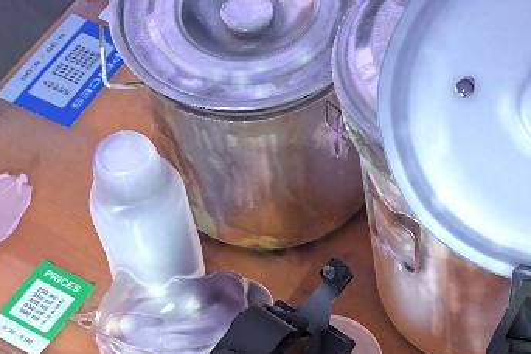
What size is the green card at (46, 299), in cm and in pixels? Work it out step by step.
Physical span: about 11.8 cm
Edge pixels: (10, 343), (69, 273)
Span in the image = sqrt((69 - 10)^2 + (343 - 273)^2) = 92 px
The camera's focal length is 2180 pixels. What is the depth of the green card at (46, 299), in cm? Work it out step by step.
Distance = focal length * physical span / span in the image = 2180 * 11.8 / 92 = 279.6 cm
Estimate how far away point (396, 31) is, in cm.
210.2
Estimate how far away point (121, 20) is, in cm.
249.4
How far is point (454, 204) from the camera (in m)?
2.091
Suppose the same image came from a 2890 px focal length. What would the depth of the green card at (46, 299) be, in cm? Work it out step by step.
Distance = focal length * physical span / span in the image = 2890 * 11.8 / 92 = 370.7 cm
